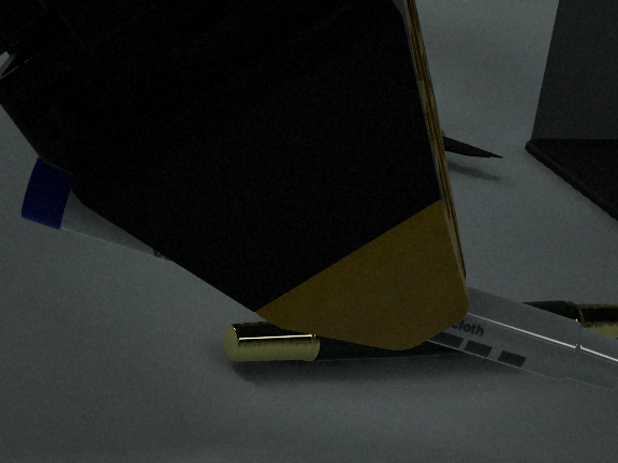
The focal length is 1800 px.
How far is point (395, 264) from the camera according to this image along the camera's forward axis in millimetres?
291

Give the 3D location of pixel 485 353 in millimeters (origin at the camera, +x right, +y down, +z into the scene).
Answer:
(32, 22, 324)

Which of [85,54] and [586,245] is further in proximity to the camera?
[586,245]

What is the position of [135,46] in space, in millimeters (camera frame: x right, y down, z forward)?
(-28, -30, 291)

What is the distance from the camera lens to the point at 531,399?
0.42m

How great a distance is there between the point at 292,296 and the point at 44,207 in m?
0.05

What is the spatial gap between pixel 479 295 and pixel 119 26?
0.315 ft

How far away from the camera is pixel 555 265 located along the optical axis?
0.50m

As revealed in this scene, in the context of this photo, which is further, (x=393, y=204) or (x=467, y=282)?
(x=467, y=282)

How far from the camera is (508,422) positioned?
40.7 cm

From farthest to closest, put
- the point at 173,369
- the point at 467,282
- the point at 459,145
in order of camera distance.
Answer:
the point at 459,145
the point at 467,282
the point at 173,369

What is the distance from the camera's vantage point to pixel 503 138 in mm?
602

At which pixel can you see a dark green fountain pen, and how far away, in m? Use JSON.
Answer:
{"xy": [476, 151], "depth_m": 0.562}

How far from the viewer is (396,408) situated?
1.329 ft

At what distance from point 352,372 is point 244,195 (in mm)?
140

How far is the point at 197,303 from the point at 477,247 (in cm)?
9.9

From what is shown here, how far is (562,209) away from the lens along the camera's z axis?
0.55m

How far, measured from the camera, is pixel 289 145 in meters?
0.28
